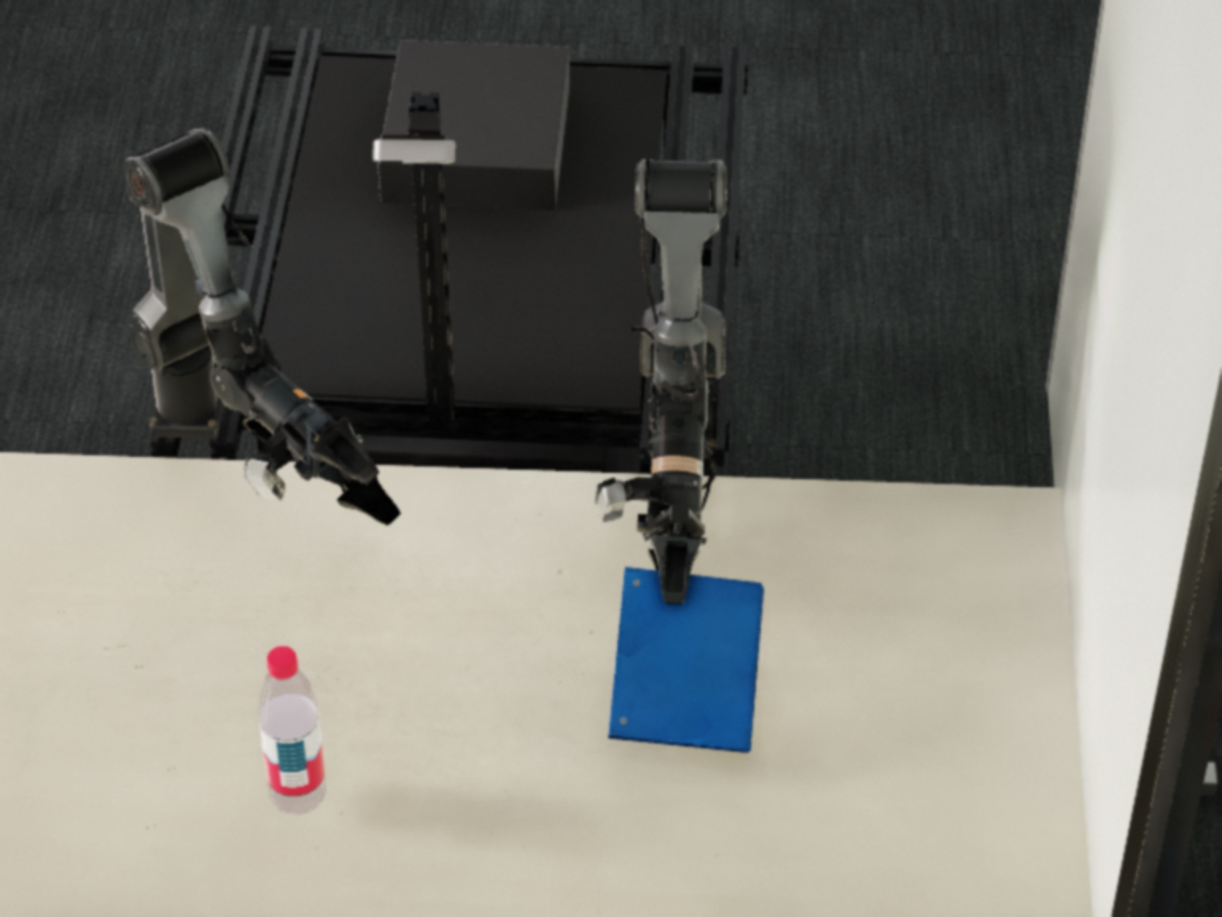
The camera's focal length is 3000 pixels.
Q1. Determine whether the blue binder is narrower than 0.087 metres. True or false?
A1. false

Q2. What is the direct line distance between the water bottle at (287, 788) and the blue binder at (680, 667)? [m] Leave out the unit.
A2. 0.4

